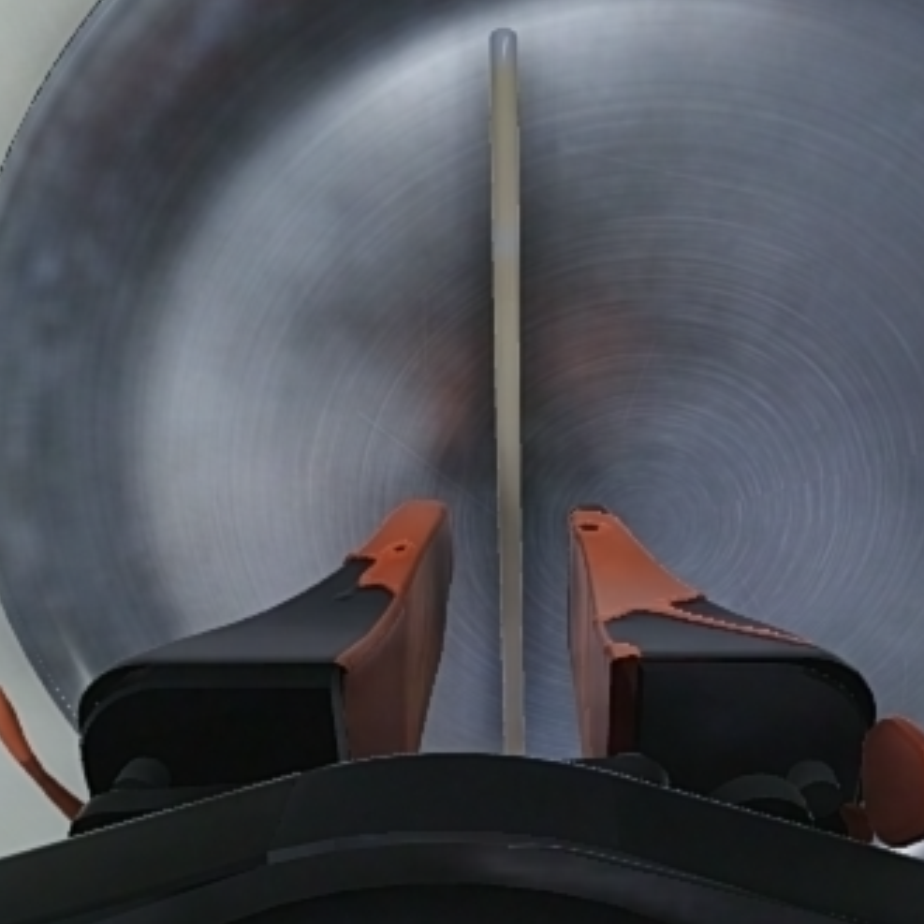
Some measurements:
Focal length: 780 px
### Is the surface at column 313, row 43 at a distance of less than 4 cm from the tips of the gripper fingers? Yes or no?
No.

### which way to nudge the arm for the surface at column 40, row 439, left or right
Left.

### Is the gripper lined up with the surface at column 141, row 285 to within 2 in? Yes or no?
No.

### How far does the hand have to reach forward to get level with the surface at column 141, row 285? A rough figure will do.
2 cm.

